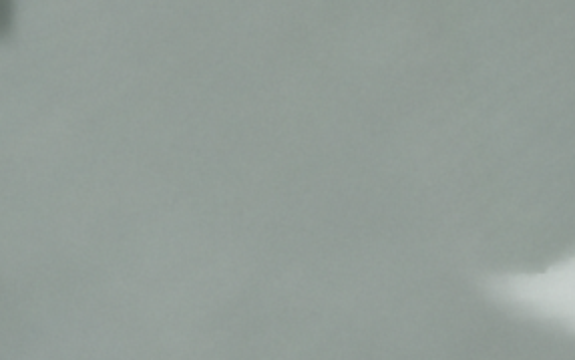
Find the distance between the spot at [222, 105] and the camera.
0.302 m.

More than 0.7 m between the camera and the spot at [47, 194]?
Nope.

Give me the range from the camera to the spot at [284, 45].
0.299 m.

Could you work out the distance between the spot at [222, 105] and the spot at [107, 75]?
0.025 m.

